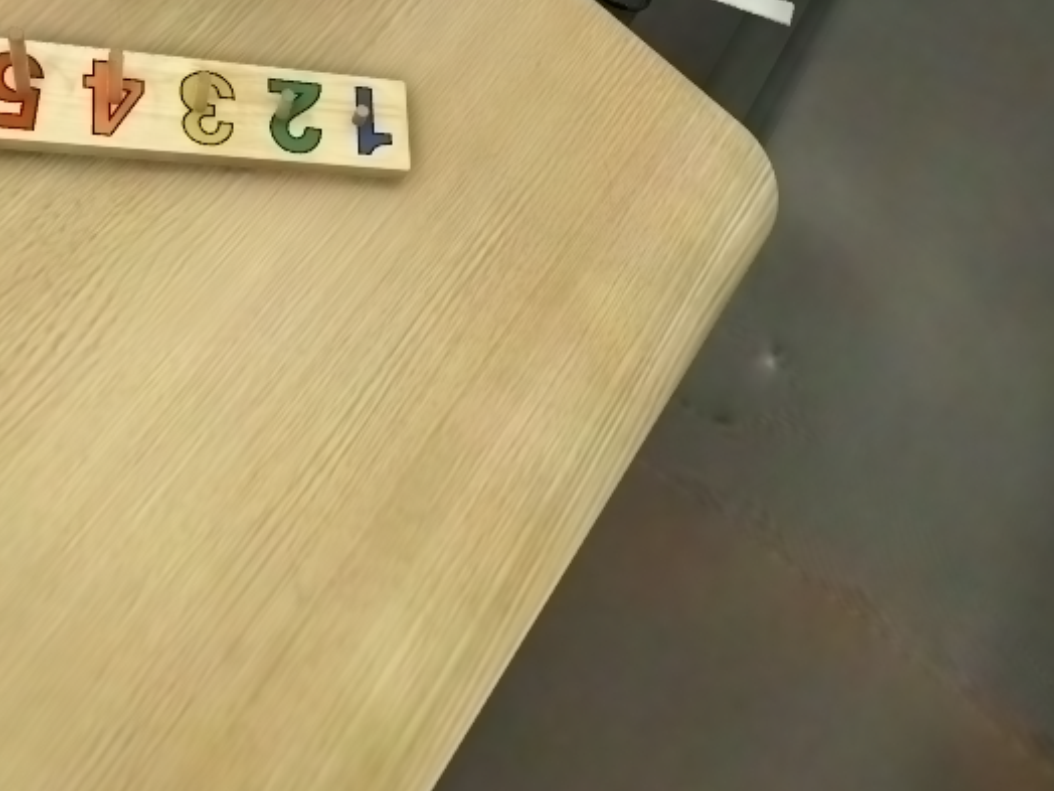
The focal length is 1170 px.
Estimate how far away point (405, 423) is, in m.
0.611
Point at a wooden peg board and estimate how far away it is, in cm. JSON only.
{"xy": [145, 107], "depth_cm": 58.8}
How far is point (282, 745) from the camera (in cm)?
54.9
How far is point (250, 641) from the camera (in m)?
0.555
